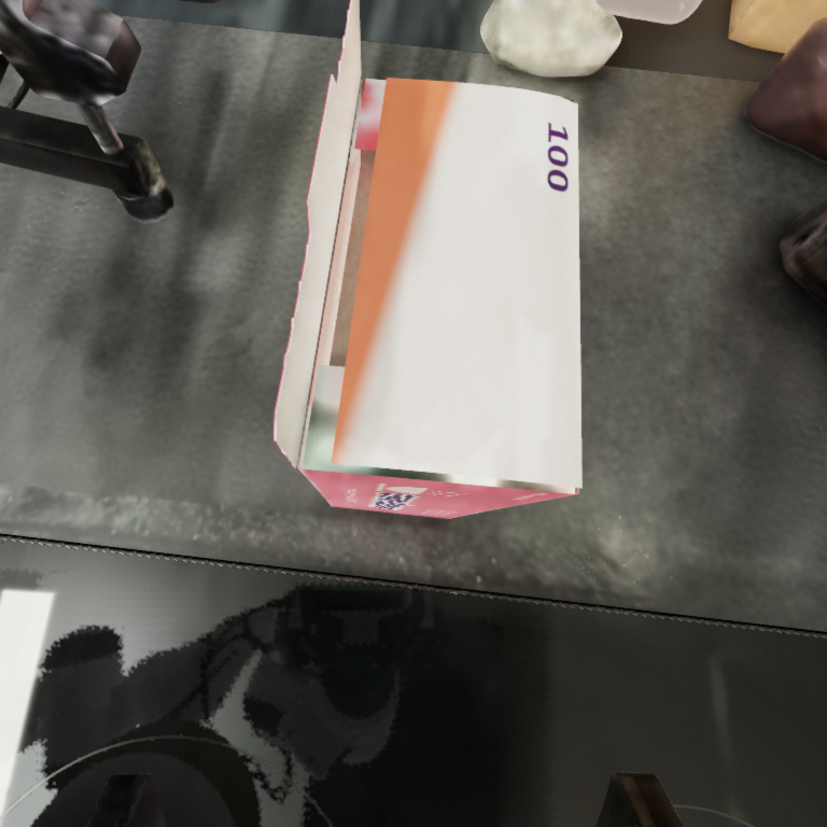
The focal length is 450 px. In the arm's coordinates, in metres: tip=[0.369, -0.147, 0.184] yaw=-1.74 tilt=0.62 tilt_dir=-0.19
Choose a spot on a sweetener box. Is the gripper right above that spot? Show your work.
Sweetener box: at (481, 208)
Spot straight below the gripper: (366, 620)
Gap right in the image ≈ 0.029 m
Gap up in the image ≈ 0.130 m
Image right, in the arm's axes = (cos(yaw), sin(yaw)) = (cos(-1.74), sin(-1.74)) = (-0.168, -0.986)
Image up, in the arm's axes = (-sin(yaw), cos(yaw)) = (0.986, -0.168)
Move = gap right × image right + gap up × image up = 0.029 × (-0.168, -0.986) + 0.130 × (0.986, -0.168) = (0.123, -0.050) m
New position = tip + move = (0.369, -0.147) + (0.123, -0.050) = (0.492, -0.197) m
Distance to move = √(0.123² + (-0.050)²) = 0.133 m
Lined up (within 0.02 m)? 0.133 ≥ 0.02, so no
